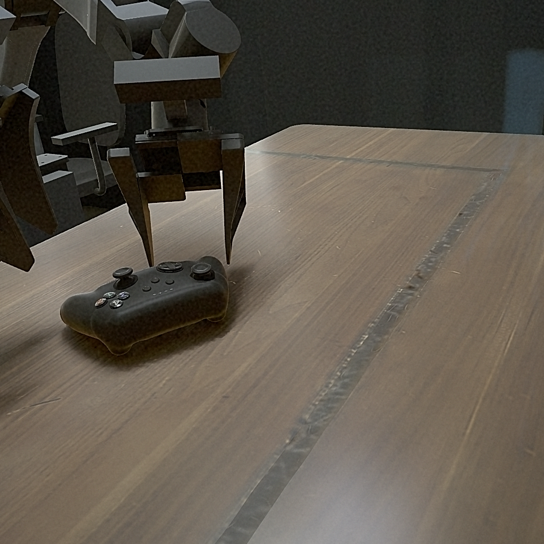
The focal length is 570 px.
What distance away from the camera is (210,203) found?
812mm

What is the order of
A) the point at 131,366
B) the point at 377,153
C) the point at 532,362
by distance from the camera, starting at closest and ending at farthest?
the point at 532,362 → the point at 131,366 → the point at 377,153

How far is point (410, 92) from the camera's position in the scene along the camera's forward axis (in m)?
2.206

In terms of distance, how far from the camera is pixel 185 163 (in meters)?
0.551

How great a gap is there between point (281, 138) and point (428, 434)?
33.00 inches

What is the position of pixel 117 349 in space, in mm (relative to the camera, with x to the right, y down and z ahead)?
(-127, 64, 471)

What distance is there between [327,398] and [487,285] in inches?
8.58

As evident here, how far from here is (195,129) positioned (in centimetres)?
52.7

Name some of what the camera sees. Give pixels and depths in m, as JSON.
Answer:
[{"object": "black controller", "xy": [156, 292], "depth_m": 0.482}]

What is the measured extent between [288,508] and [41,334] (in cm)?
30.7

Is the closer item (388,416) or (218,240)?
(388,416)

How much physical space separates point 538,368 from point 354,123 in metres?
2.093

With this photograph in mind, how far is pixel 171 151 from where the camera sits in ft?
1.829

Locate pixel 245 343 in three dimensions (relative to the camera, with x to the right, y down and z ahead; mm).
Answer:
(-22, 60, 483)

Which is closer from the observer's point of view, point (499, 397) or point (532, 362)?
point (499, 397)

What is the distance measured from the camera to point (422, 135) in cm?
104.6

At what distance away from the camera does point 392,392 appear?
0.410 meters

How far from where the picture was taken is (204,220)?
0.753 m
